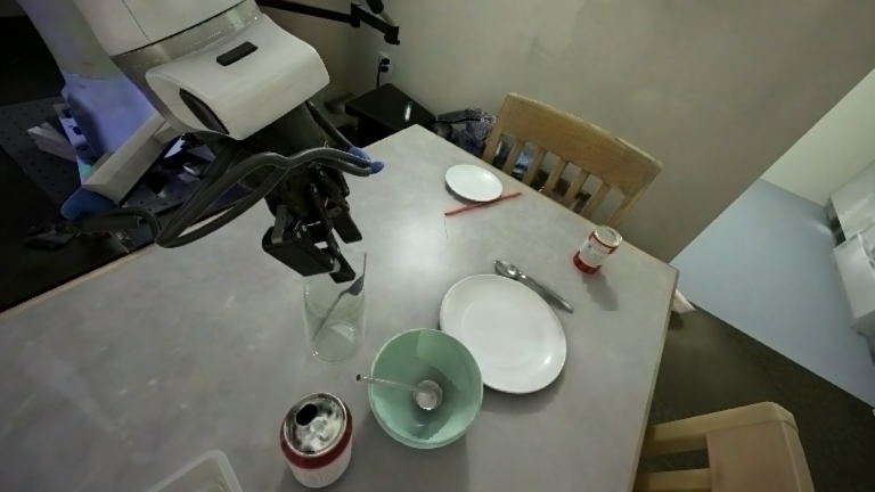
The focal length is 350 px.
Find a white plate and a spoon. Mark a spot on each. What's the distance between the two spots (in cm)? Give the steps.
White plate: at (484, 309), depth ~ 58.0 cm
Spoon: at (504, 265), depth ~ 65.8 cm
Difference across the image ~ 8.3 cm
Depth difference = 65.8 - 58.0 = 7.8 cm
Total distance = sqrt(difference across the image**2 + depth difference**2) = sqrt(8.3**2 + 7.8**2) = 11.4 cm
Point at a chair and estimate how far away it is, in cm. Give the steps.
Location: (628, 160)
Edges: (496, 118), (639, 198)
Size in pixels = sqrt((639 - 496)**2 + (198 - 118)**2) = 164 px
Actual size ~ 40.9 cm
Distance = focal length * actual size / size in pixels = 350 * 40.9 / 164 = 87.3 cm
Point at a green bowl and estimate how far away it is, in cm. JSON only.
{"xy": [410, 360], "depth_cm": 47.8}
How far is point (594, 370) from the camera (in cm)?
54.6
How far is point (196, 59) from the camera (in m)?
0.182
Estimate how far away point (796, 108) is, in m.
1.179
